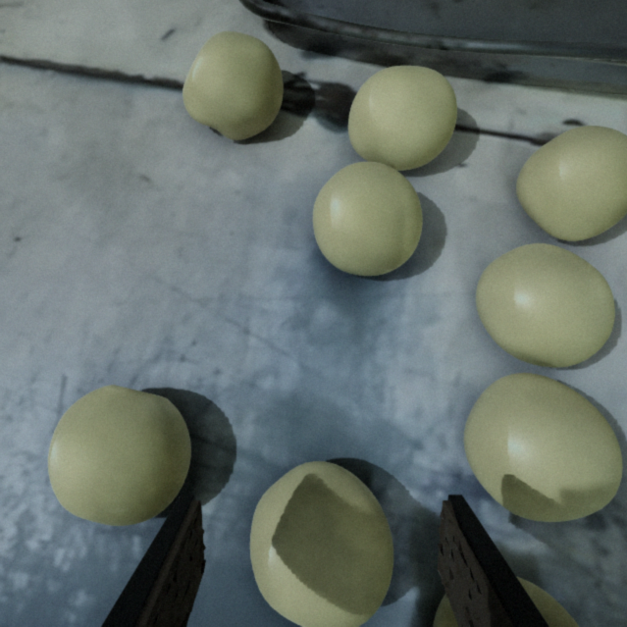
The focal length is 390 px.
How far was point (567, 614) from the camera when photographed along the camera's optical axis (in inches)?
5.67

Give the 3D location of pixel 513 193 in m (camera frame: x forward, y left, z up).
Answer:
(0.229, -0.119, 0.071)

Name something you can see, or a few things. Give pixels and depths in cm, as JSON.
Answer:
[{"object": "raw dough ball", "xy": [415, 121], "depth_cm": 20.4}]

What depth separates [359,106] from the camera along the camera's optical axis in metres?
0.21

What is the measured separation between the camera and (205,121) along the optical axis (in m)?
0.23

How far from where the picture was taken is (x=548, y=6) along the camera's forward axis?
0.26 m

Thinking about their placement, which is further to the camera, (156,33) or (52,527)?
(156,33)

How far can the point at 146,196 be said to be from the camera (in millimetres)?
230

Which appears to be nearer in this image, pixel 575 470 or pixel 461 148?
pixel 575 470

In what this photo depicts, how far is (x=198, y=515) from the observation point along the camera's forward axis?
0.366 ft

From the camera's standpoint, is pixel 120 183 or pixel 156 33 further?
pixel 156 33

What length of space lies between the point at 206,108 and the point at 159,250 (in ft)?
0.28

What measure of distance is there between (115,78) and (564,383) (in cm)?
32.7

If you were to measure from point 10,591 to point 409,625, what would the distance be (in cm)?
17.5

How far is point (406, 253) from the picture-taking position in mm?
194

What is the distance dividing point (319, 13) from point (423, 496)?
30.5 cm

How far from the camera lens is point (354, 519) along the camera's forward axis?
148 millimetres

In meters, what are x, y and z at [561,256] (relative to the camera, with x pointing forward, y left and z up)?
(0.178, -0.115, 0.026)
